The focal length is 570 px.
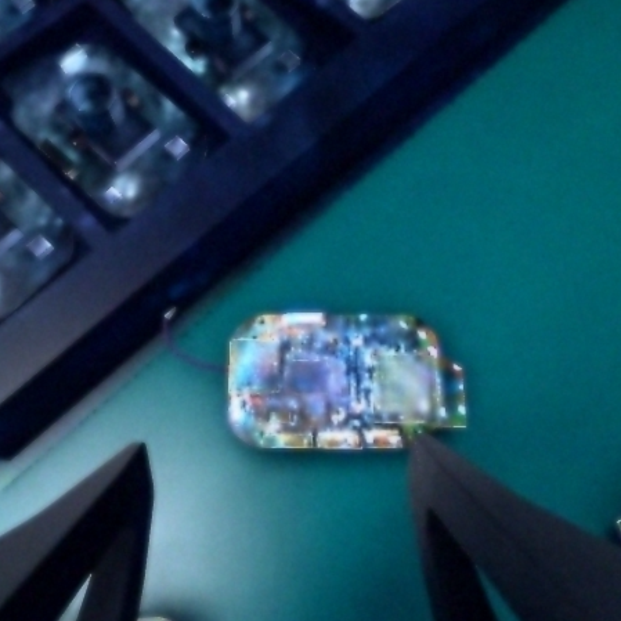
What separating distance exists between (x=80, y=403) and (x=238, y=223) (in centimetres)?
7.2

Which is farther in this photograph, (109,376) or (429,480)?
(109,376)

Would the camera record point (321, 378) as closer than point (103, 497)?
No

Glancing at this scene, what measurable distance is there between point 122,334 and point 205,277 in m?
0.03

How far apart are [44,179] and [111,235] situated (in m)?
0.03

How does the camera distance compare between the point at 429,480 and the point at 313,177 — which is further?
the point at 313,177

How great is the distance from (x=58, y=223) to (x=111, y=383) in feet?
0.16

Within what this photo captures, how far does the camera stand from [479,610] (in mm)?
93

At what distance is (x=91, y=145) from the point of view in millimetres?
170

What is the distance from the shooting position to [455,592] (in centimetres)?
9.5

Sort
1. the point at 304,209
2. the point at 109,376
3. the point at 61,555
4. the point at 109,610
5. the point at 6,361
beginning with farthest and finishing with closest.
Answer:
the point at 304,209, the point at 109,376, the point at 6,361, the point at 109,610, the point at 61,555

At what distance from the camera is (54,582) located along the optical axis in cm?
6.7

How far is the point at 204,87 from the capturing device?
17.5 cm

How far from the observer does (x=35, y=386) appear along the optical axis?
0.15 metres

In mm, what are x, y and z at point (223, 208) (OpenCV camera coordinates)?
(-25, -28, 162)

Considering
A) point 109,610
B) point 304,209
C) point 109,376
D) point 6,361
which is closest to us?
point 109,610

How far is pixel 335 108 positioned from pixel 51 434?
129mm

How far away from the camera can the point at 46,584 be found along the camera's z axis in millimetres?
64

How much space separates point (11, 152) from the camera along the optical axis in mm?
166

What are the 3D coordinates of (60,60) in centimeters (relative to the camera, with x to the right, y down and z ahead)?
(-7.7, -7.7, 17.9)

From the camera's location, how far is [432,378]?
0.524 ft

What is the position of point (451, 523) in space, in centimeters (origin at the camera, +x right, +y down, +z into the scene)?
(2.2, 3.4, 8.9)

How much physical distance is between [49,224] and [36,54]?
0.197 ft
